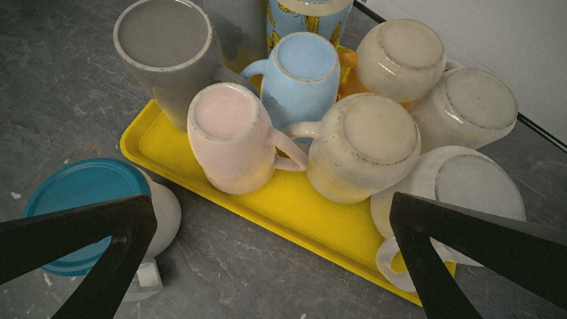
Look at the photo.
Query: camera to the cream mug near (347,139) distance pls
A) 38.1 centimeters
B) 17.7 centimeters
C) 82.1 centimeters
D) 8.2 centimeters
Result: B) 17.7 centimeters
Query: If I'm looking through this camera, how far away is pixel (261,144)?
A) 34.6 centimeters
B) 65.8 centimeters
C) 18.2 centimeters
Result: C) 18.2 centimeters
Query: What's the depth of the pink mug near (219,115) in this frame?
A) 16.9 centimeters
B) 23.9 centimeters
C) 12.0 centimeters
D) 8.5 centimeters
Result: A) 16.9 centimeters
